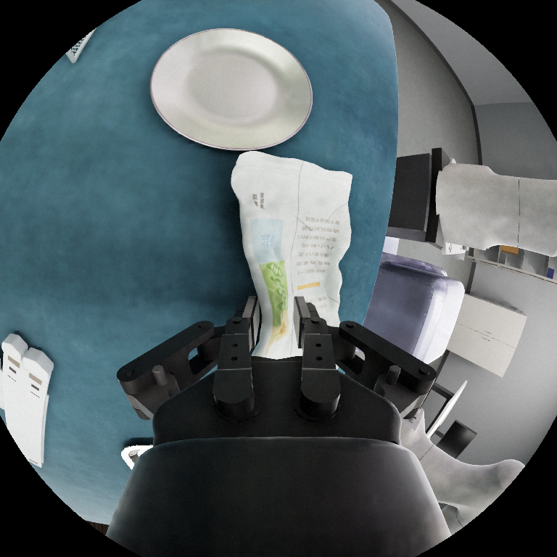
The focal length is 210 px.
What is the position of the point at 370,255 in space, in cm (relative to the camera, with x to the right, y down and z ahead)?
(10.6, -2.6, 22.9)

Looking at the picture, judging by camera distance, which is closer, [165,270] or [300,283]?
[165,270]

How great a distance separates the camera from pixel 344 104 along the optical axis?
0.168m

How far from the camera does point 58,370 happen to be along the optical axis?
0.109 meters

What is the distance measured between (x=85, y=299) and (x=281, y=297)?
154 mm

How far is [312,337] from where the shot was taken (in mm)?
89

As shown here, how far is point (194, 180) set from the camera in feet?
0.444

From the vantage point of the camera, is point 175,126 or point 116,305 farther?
point 116,305

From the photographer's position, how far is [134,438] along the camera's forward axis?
0.510ft

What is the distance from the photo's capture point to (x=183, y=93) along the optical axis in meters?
0.108

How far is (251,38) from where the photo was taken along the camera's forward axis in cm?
10.2

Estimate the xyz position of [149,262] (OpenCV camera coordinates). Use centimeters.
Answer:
(-9.4, -1.1, 13.6)

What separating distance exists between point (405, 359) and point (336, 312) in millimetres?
125

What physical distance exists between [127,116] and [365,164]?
22.9 centimetres

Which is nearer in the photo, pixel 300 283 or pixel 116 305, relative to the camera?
pixel 116 305

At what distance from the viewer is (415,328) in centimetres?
34.1

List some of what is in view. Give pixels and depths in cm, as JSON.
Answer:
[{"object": "round disc", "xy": [245, 86], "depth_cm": 12.6}, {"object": "long white slab", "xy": [51, 364], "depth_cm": 10.2}]

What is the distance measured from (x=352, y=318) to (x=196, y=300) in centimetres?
17.5
